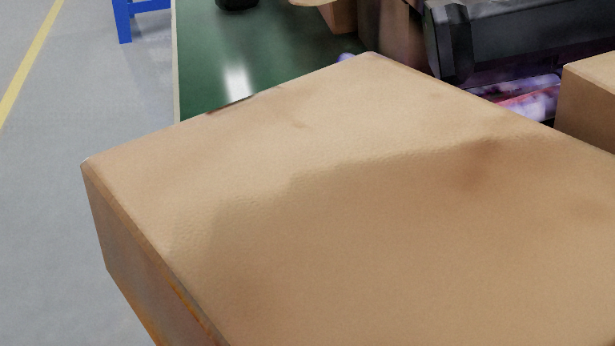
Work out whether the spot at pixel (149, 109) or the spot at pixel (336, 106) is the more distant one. spot at pixel (149, 109)
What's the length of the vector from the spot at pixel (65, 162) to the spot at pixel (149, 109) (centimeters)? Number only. 35.0
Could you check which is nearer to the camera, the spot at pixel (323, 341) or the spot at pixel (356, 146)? spot at pixel (323, 341)
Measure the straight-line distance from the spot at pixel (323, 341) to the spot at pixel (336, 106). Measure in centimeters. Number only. 11.1
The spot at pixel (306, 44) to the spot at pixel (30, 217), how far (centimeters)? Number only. 128.5
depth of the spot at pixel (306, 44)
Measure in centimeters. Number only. 40.8
